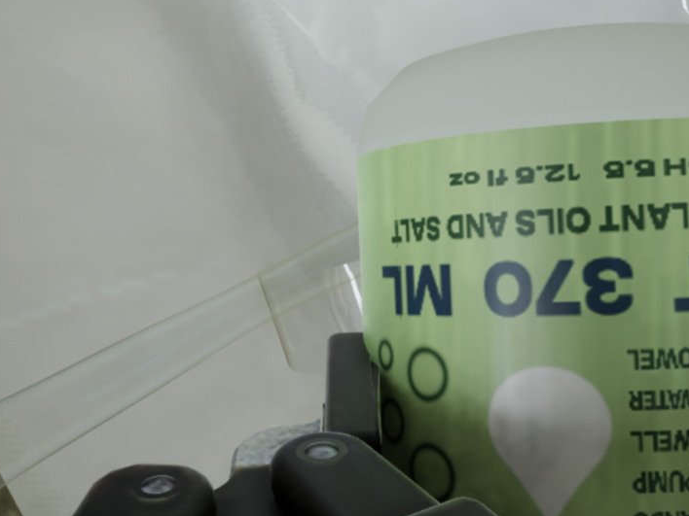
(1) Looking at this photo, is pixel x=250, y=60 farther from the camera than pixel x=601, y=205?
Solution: Yes
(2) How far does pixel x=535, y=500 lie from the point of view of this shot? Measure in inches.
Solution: 5.0 in
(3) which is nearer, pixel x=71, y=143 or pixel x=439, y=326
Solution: Pixel x=439, y=326
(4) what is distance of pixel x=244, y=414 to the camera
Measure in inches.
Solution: 11.6 in
